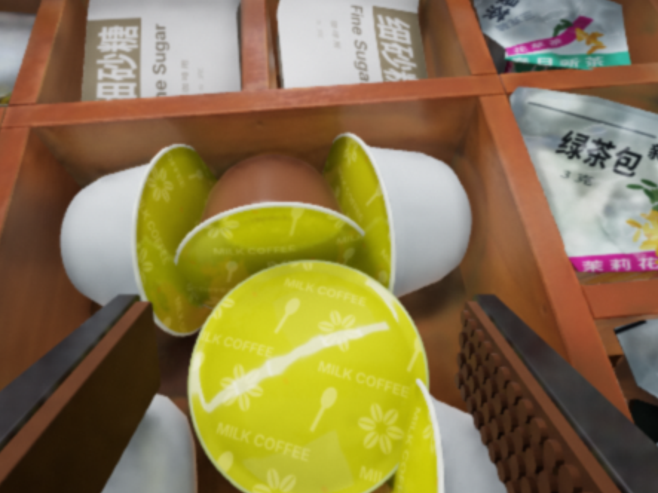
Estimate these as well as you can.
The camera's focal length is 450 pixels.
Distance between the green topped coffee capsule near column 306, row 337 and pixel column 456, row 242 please ~48 mm
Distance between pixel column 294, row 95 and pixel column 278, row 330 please ~63 mm
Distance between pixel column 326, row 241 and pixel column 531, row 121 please ~64 mm
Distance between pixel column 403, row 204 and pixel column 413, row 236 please ~9 mm
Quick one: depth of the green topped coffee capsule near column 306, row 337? Close to 104 mm.
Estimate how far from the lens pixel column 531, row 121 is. 121 mm or so.
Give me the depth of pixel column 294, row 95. Its depth is about 122 mm.
